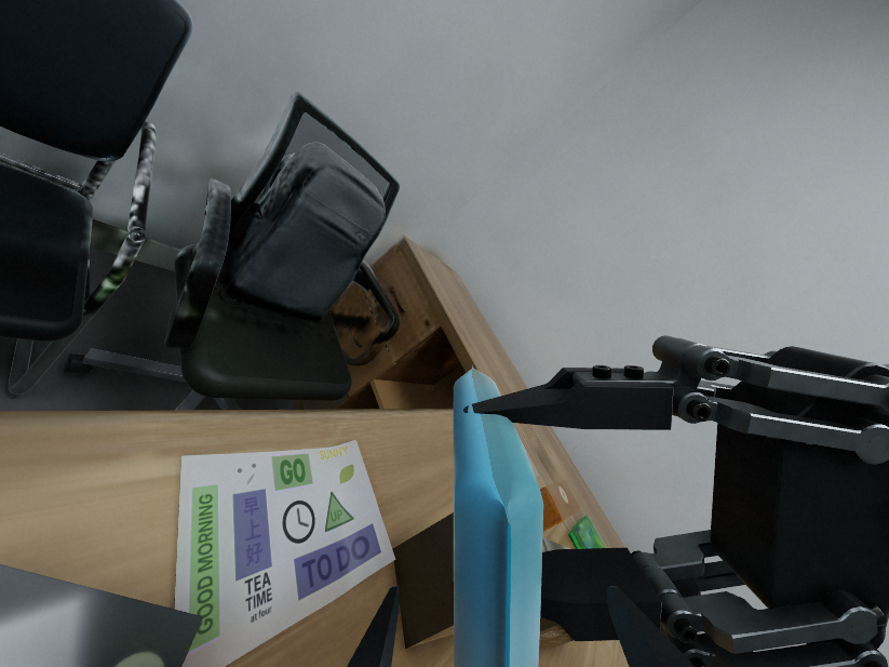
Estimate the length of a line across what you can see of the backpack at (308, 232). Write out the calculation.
Physical size ≈ 45.7 cm
Edge pixels: (252, 306), (357, 170)
Size in pixels = √((357 - 252)² + (306 - 170)²) = 172 px
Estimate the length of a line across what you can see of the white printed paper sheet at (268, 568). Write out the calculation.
Physical size ≈ 19.1 cm
Edge pixels: (175, 577), (395, 557)
Size in pixels = √((395 - 175)² + (577 - 557)²) = 221 px
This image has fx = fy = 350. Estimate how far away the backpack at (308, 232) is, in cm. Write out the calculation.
Depth = focal length × physical size / size in pixels = 350 × 45.7 / 172 = 93.0 cm
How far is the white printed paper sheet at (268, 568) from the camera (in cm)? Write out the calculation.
Depth = focal length × physical size / size in pixels = 350 × 19.1 / 221 = 30.2 cm
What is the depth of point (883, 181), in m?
1.073
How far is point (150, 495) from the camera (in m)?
0.263
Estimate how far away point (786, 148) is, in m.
1.215
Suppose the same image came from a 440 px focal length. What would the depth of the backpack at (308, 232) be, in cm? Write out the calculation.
Depth = focal length × physical size / size in pixels = 440 × 45.7 / 172 = 116.9 cm
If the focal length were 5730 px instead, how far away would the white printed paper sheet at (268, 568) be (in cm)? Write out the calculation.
Depth = focal length × physical size / size in pixels = 5730 × 19.1 / 221 = 495.2 cm
